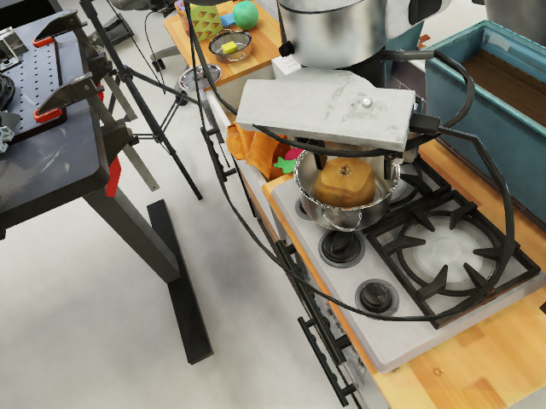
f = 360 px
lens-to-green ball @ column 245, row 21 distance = 34.3 inches
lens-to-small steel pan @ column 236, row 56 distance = 31.6 inches
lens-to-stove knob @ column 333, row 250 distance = 17.6 inches
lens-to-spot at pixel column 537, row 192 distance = 15.5 inches
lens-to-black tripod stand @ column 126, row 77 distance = 48.3 inches
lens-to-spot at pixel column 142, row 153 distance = 62.6 inches
